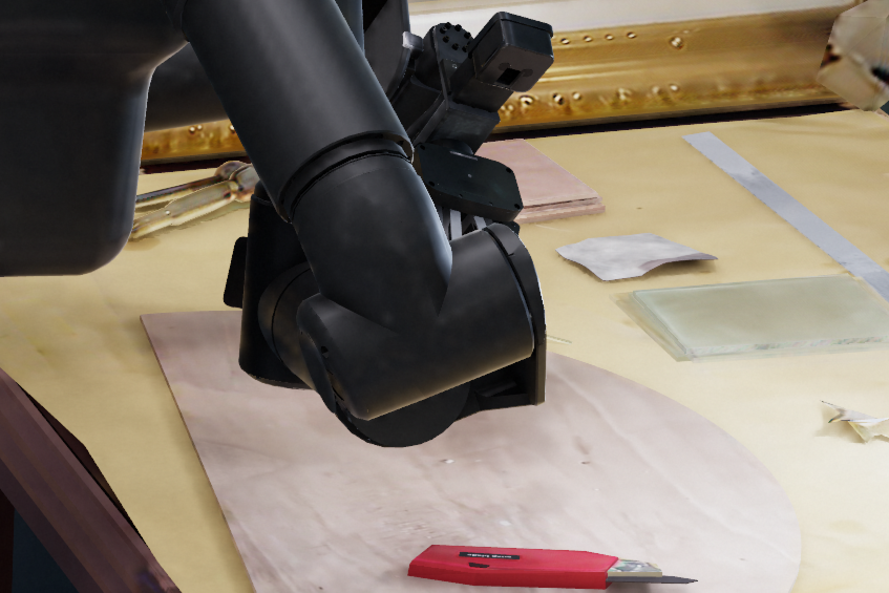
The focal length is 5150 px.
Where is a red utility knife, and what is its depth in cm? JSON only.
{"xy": [443, 558], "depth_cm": 331.2}
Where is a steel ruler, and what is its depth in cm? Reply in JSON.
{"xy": [850, 261], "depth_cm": 389.4}
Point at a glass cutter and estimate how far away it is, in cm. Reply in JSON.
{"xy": [182, 206], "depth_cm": 388.6}
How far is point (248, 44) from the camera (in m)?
2.89
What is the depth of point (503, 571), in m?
3.30
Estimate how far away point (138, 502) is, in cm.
341.2
